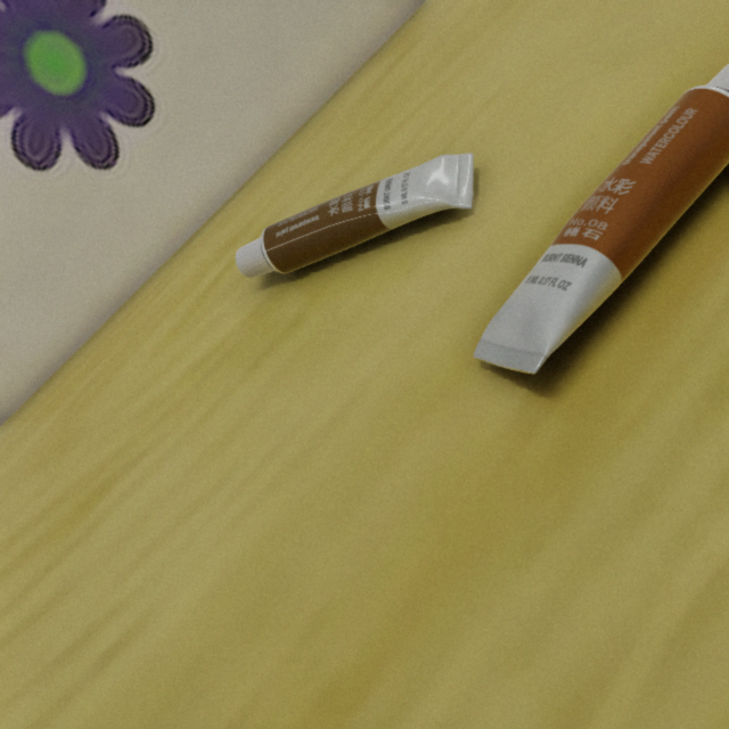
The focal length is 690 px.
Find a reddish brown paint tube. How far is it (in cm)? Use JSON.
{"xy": [624, 235], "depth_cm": 10.0}
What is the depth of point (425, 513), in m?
0.099
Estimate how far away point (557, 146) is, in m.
0.146
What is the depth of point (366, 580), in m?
0.097
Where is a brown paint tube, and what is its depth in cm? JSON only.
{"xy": [295, 252], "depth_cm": 16.7}
